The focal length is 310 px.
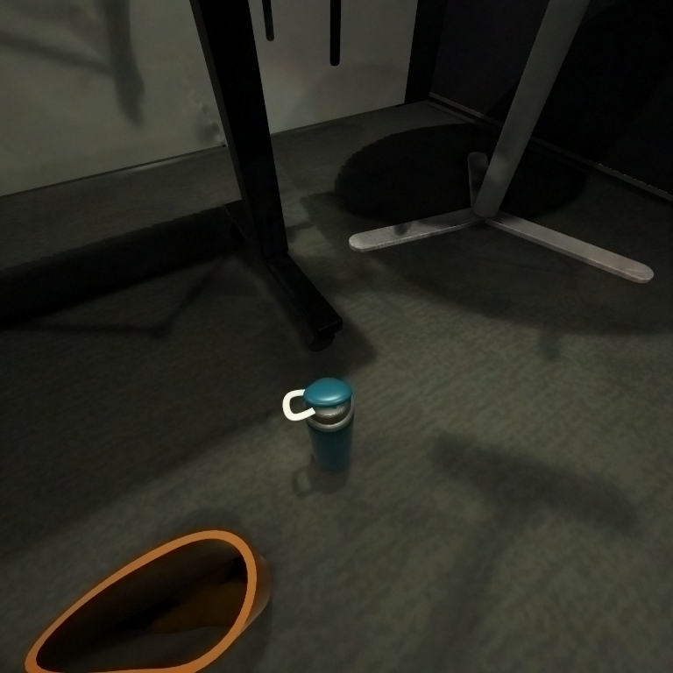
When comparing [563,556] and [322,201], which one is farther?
[322,201]

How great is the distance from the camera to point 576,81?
119.5 cm

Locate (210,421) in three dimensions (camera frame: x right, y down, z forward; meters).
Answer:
(-0.256, 0.172, 0.627)

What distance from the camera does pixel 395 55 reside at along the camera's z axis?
1582 mm

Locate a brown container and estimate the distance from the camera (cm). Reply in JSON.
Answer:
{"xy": [152, 596], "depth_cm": 40.6}

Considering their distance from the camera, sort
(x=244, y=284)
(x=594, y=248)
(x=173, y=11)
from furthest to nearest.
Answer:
(x=173, y=11)
(x=594, y=248)
(x=244, y=284)

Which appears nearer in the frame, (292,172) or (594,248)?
(594,248)

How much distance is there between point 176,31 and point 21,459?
1446 mm

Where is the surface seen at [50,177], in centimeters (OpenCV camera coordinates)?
(-112.1, -62.3, 120.5)

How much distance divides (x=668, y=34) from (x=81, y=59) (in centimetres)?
190.3

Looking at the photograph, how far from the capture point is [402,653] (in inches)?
16.60

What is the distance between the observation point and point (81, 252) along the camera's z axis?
96.9 centimetres

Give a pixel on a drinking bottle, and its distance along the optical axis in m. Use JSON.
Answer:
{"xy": [320, 399], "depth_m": 0.386}

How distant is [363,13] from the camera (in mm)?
1384

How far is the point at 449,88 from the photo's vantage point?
5.497ft

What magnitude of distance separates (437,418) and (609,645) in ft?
1.216

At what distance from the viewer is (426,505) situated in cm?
53.1

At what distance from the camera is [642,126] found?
1.086 m

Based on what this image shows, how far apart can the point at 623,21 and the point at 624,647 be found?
169.5 centimetres
